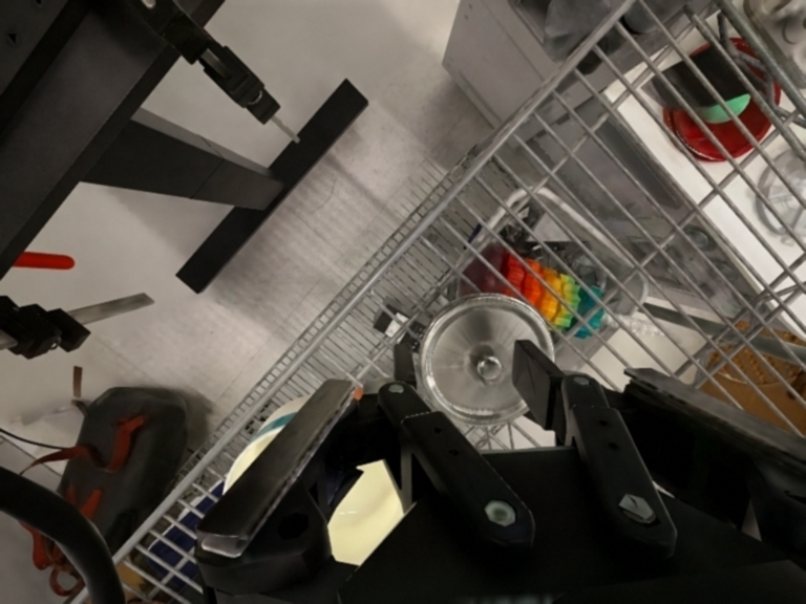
end effector to pixel (66, 262) axial (cm): 25
sideways offset of pixel (66, 262) from fingertips (cm): left: 37
pixel (8, 36) lateral position vs fingertips (cm): left: 24
fingers-to-pixel (56, 203) vertical offset, tool frame (cm): up: 6
L/R offset from the jaws to pixel (56, 203) (cm): left: 25
Wrist image vertical direction from the tool axis for pixel (8, 36): up
